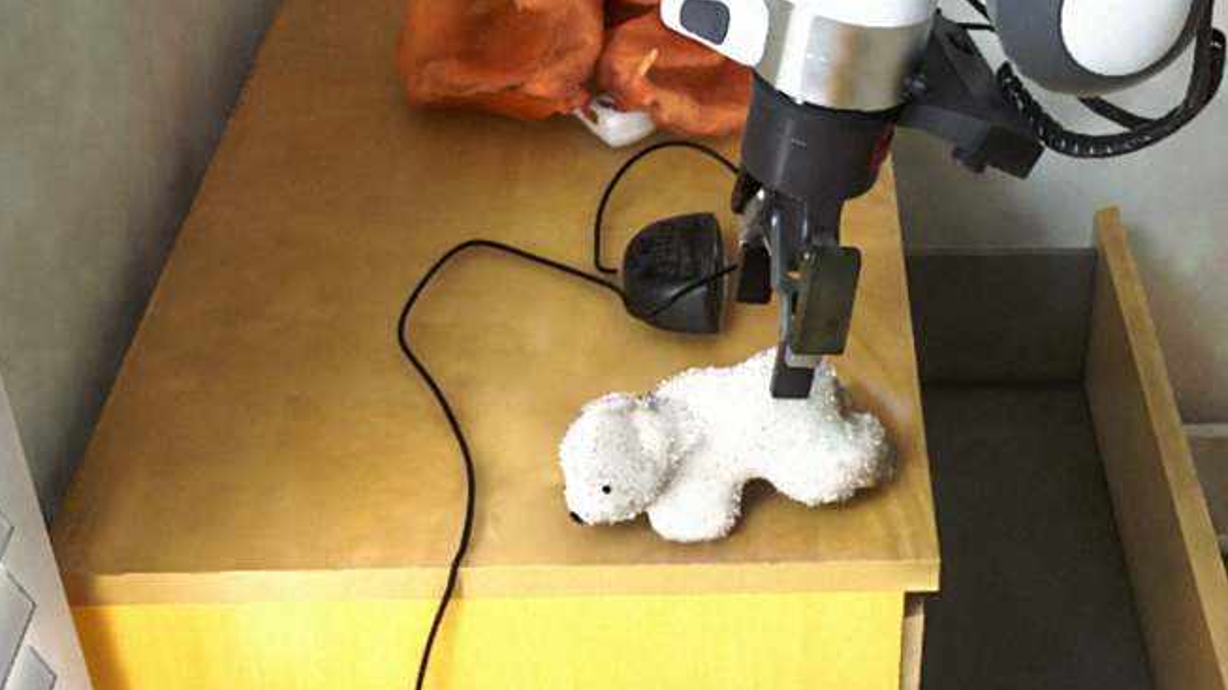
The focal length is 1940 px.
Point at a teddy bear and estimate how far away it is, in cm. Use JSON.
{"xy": [610, 444], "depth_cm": 103.7}
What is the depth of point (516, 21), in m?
1.41
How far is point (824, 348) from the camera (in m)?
0.98
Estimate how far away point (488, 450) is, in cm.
113.5
